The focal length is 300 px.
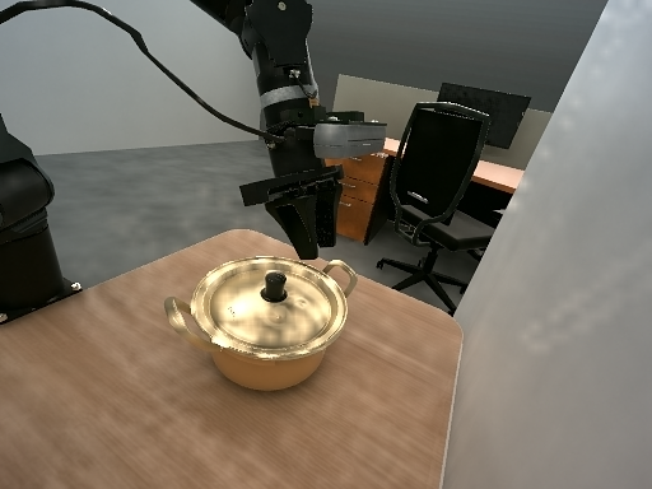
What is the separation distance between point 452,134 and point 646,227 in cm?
134.5

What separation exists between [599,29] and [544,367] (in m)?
0.42

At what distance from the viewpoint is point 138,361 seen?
304 mm

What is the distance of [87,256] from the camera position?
160.2cm

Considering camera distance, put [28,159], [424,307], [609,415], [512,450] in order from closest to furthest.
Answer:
[609,415]
[512,450]
[28,159]
[424,307]

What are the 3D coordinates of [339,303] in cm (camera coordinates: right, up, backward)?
(1.5, -6.7, -33.3)

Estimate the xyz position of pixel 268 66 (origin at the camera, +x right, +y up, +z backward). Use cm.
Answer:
(-5.3, 16.2, -26.8)

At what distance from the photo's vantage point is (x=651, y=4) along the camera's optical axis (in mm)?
233

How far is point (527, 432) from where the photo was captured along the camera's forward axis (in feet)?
0.51

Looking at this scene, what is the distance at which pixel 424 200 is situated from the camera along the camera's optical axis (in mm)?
1446

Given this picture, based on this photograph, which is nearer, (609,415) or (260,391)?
(609,415)

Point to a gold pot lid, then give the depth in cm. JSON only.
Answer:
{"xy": [304, 299], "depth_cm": 32.4}

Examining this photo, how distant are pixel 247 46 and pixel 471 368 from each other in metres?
0.41

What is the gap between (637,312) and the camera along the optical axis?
0.373 feet

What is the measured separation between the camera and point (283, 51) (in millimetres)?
262

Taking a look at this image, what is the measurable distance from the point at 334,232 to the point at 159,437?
0.25 metres

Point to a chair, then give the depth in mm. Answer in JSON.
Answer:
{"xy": [450, 170], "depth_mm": 1336}

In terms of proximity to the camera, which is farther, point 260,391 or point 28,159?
point 28,159

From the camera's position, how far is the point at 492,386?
0.23m
